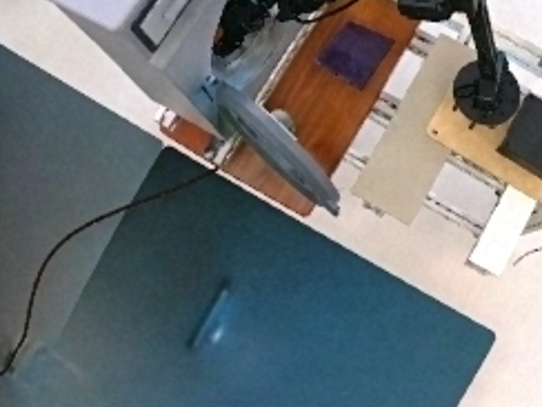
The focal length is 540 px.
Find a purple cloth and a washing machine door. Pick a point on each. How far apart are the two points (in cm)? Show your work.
Purple cloth: at (343, 54), depth ~ 96.2 cm
Washing machine door: at (292, 156), depth ~ 63.1 cm
Offset across the image ~ 23.2 cm
Depth offset = 96.2 - 63.1 = 33.1 cm
Total distance = sqrt(offset across the image**2 + depth offset**2) = sqrt(23.2**2 + 33.1**2) = 40.4 cm
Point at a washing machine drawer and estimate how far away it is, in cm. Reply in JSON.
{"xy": [156, 30], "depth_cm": 54.9}
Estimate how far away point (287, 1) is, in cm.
62.4
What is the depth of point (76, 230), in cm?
168.5
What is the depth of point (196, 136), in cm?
96.2
